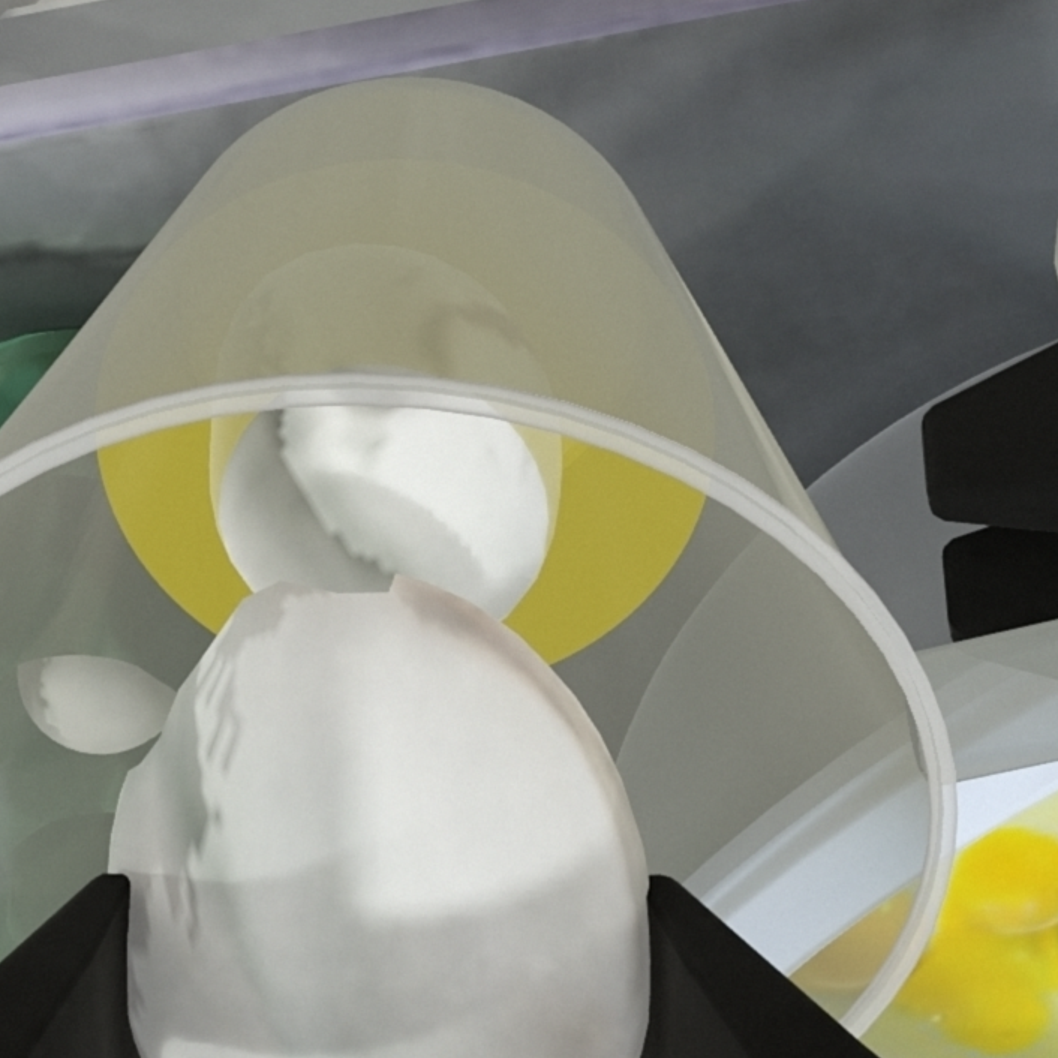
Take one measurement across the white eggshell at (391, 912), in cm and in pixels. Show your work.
Real span ≈ 3.7 cm
Edges: (129, 926), (645, 899)
Span in the image = √((645 - 129)² + (926 - 899)²) = 517 px
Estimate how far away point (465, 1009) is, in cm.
8.8
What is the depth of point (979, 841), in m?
0.403
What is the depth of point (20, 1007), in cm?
8.3
